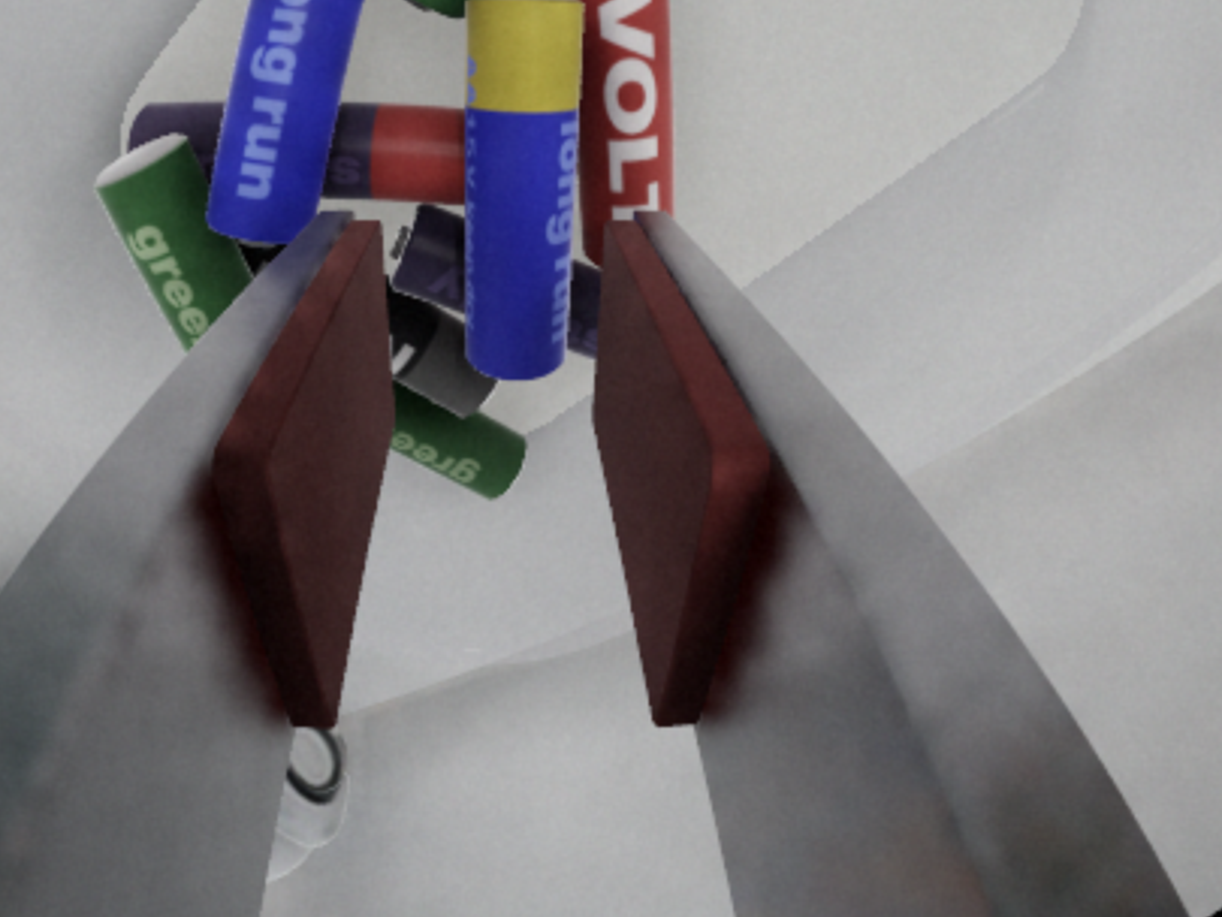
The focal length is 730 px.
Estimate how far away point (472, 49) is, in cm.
7.8
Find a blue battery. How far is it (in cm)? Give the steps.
Position in the image: (514, 245)
Opposite edges: (465, 187), (575, 187)
Size in pixels = 575 - 465 = 110 px
Physical size ~ 1.3 cm
Distance from the camera = focal length * physical size / size in pixels = 730 * 1.3 / 110 = 8.6 cm
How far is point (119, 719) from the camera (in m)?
0.023
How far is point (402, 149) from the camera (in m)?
0.090
